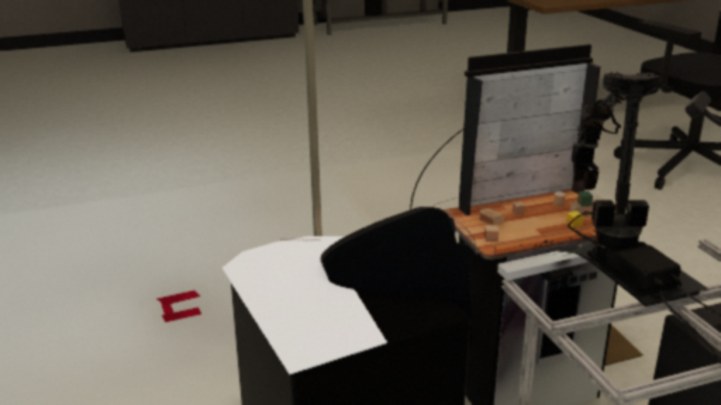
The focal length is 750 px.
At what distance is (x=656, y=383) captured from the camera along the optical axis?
128.9cm

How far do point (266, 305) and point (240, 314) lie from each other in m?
0.14

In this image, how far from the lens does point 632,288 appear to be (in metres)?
1.51

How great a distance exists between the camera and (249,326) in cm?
169.5

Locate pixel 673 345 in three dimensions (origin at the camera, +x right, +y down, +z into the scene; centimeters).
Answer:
(67.1, 30.6, 161.0)

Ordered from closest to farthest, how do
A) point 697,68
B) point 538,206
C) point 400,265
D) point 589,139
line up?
point 400,265 → point 589,139 → point 538,206 → point 697,68

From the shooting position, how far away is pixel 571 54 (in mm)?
1868

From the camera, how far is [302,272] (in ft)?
5.80

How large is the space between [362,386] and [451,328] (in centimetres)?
22.2

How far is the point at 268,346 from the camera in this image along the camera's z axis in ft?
5.18

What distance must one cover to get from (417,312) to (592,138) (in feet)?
2.00

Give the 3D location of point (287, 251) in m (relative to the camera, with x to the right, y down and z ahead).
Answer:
(-0.179, 0.120, 1.859)

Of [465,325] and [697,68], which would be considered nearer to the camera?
[465,325]

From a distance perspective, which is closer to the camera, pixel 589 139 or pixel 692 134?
pixel 589 139

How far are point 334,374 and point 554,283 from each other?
2.125 ft

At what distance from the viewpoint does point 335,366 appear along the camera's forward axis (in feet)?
4.85

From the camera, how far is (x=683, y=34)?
298.4 centimetres

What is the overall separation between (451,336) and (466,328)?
39 mm

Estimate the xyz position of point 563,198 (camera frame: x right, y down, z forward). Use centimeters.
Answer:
(52.7, -0.9, 194.7)

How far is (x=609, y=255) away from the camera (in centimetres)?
157.4

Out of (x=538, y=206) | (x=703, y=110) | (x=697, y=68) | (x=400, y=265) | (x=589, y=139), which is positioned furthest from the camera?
(x=697, y=68)

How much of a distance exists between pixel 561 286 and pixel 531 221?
175 mm

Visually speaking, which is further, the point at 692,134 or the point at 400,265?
the point at 692,134
